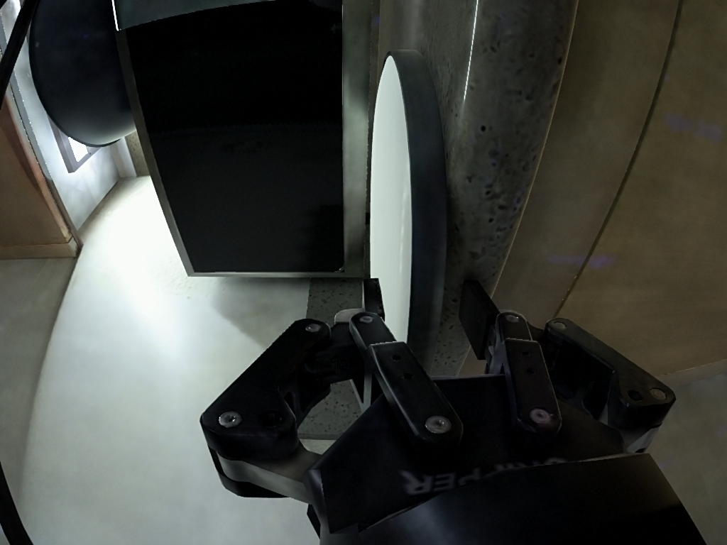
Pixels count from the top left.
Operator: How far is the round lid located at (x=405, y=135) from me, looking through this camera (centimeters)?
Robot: around 15.9 centimeters
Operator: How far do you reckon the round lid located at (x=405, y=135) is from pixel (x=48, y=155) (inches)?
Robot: around 29.1 inches
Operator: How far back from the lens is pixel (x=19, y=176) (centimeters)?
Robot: around 42.5 centimeters
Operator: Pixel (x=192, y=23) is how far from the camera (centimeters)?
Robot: around 25.3 centimeters
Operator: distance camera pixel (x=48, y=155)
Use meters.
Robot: around 0.503 meters
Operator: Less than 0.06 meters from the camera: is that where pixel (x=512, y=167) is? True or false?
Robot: false
